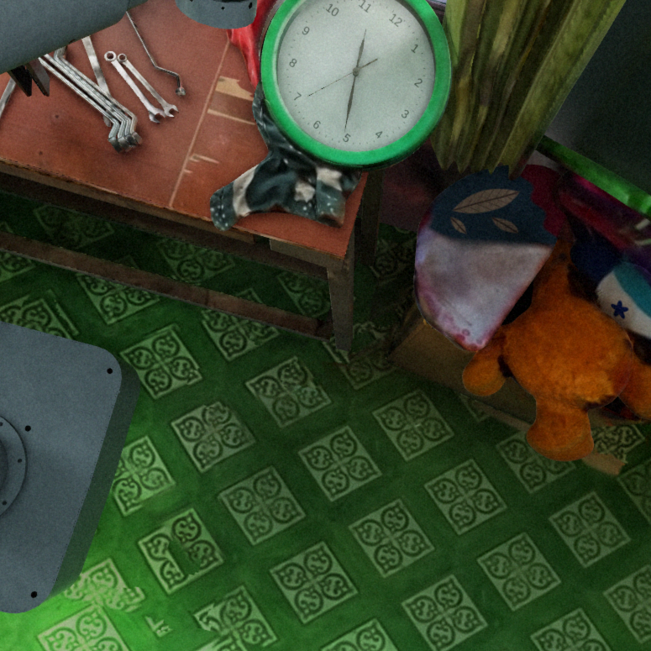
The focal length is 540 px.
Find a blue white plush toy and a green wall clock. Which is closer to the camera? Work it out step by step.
Blue white plush toy: pixel (644, 309), depth: about 99.0 cm
Green wall clock: pixel (342, 67), depth: about 80.3 cm
Comparison: 80.3 < 99.0
Closer: green wall clock
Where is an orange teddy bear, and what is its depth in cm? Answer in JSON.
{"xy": [551, 346], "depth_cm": 98.9}
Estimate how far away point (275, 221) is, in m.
0.81
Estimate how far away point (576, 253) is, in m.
1.02
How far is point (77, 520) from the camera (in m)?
1.11
